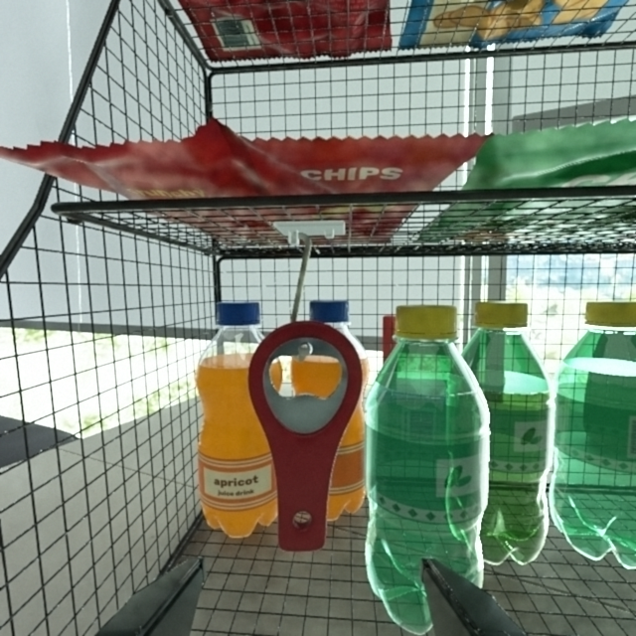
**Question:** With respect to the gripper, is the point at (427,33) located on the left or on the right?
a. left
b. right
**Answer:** b

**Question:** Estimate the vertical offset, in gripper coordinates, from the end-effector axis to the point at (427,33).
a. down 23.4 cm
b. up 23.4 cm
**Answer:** b

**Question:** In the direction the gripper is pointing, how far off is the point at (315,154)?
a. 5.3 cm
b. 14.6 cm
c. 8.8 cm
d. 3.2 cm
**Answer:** d

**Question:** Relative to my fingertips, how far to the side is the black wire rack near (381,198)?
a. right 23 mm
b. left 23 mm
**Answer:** a

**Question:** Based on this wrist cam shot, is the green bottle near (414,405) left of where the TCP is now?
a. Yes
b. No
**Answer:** b

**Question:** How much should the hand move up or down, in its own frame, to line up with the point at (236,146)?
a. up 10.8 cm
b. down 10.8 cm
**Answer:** a

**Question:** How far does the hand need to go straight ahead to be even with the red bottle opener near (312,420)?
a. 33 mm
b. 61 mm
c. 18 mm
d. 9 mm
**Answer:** b

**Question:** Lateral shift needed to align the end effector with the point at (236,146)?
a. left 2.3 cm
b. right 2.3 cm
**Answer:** a

